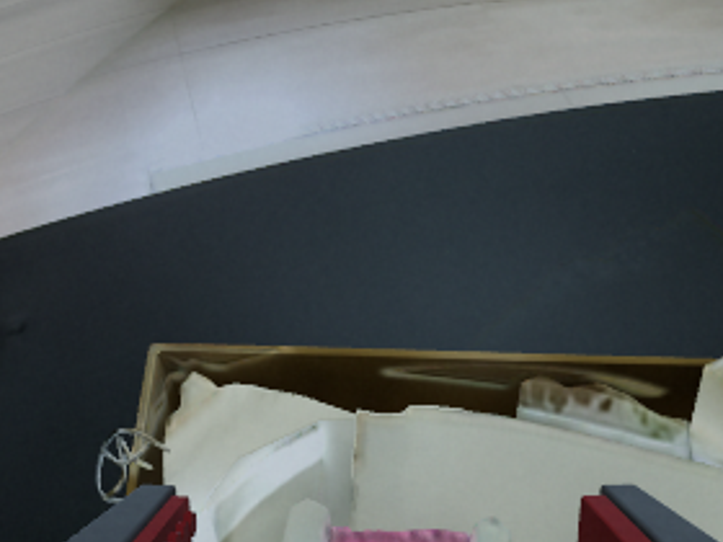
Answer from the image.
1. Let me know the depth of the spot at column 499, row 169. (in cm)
I'd say 24.9 cm.
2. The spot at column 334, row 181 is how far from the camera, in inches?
Looks like 9.7 in.
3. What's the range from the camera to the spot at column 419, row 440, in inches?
Maybe 5.3 in.
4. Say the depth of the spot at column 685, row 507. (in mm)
It's 129 mm away.
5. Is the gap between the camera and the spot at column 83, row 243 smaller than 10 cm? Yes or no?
No.
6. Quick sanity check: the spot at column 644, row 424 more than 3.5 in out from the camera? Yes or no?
Yes.
